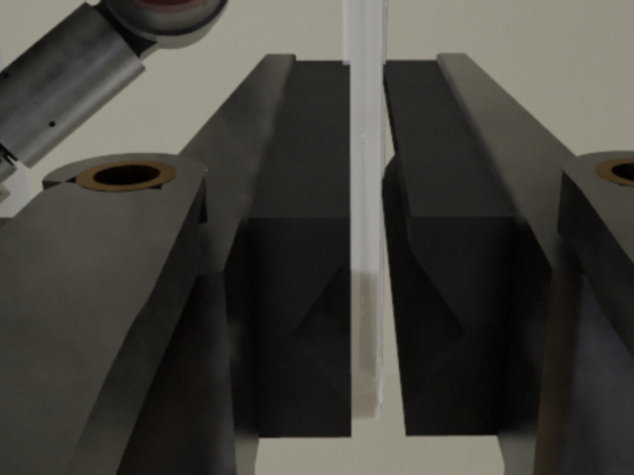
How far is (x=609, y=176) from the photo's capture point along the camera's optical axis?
0.052 metres

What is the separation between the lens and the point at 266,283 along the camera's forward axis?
65mm

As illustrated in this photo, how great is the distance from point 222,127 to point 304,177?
0.61 inches

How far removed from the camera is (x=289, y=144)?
81mm

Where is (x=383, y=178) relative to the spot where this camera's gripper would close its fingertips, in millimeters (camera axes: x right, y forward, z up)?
(3, 1, -7)

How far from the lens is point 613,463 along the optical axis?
5.4 cm

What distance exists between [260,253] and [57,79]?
445mm

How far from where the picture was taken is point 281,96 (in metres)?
0.096

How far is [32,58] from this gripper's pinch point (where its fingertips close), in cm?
40.4

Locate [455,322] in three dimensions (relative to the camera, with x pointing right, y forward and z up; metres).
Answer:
(0.011, 0.069, -0.007)

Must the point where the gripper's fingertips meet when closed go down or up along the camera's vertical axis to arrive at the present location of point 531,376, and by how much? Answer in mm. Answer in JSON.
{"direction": "down", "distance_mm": 24}

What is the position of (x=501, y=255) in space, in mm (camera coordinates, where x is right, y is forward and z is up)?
(14, 64, -1)

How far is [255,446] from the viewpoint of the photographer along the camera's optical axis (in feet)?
0.222

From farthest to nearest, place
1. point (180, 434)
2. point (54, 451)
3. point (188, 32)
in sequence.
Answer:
point (188, 32) > point (180, 434) > point (54, 451)

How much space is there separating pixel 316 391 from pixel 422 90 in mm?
46

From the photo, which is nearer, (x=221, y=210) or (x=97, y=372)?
(x=97, y=372)

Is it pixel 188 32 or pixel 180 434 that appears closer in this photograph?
pixel 180 434

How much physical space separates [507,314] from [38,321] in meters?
0.039

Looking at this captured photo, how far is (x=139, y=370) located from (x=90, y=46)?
18.60 inches

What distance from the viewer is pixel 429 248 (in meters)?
0.064

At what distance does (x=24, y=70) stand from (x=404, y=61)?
405 mm

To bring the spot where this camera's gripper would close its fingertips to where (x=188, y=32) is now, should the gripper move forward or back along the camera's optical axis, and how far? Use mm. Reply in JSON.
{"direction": "forward", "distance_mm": 348}

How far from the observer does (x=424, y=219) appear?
63 millimetres

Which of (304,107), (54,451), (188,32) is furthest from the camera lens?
(188,32)

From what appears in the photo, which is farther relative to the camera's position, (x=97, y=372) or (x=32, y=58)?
(x=32, y=58)

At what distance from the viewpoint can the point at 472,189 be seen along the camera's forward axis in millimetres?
68

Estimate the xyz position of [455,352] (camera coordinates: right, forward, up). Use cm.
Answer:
(1.1, 6.7, -0.9)
